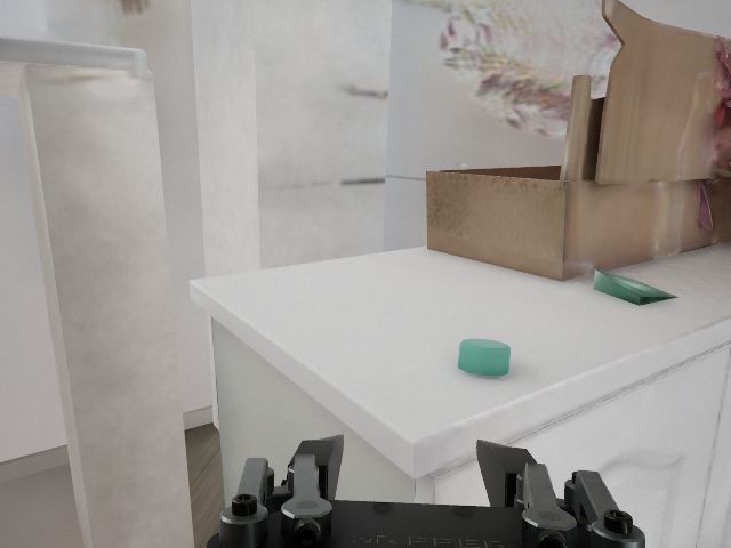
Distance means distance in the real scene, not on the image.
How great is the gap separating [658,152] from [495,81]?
3.865ft

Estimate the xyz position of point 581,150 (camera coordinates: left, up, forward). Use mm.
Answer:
(-237, 135, 587)

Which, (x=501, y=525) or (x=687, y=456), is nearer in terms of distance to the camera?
(x=501, y=525)

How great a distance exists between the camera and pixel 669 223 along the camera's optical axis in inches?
28.35

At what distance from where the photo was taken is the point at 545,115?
5.178ft

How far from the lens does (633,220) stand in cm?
66.8

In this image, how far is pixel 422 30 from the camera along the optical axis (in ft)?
6.397

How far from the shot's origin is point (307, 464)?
0.144 m

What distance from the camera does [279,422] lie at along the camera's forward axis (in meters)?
0.505

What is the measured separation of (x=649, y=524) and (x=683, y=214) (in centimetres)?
43.0

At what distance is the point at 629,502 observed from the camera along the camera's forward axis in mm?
470

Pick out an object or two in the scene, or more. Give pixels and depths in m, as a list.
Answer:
- green packet [613, 281]: 0.551 m
- cardboard box [648, 201]: 0.680 m

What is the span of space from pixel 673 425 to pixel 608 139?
294 millimetres

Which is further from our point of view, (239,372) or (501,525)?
(239,372)

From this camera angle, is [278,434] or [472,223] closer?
[278,434]

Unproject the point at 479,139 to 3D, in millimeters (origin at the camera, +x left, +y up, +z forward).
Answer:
(-382, 451, 1804)

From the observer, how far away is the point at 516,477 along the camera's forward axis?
15.9 centimetres

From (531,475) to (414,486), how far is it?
0.211 meters
